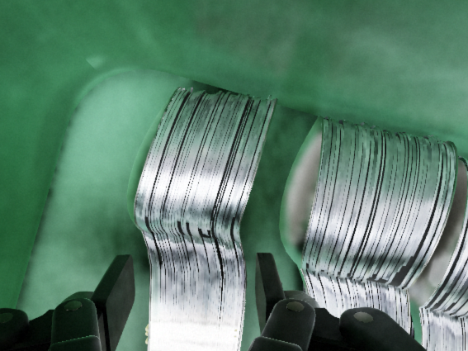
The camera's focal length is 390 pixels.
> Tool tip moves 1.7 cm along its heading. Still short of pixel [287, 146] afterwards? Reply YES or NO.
YES
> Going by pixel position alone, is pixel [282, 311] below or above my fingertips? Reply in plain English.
Pixel [282, 311] appears below the fingertips in the 2D image.
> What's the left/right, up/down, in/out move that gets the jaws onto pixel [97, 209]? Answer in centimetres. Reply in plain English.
You'd move 4.8 cm to the left, 1.9 cm up and 2.6 cm forward.
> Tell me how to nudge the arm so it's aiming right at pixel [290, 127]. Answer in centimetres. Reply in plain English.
4.3 cm to the right and 5.6 cm up, then it's aligned.
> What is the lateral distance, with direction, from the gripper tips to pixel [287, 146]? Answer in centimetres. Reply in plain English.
Roughly 4.2 cm to the right.
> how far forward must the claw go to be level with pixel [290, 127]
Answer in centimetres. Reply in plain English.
3.7 cm more.
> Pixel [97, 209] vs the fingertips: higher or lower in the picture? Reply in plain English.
Pixel [97, 209] is higher in the picture.
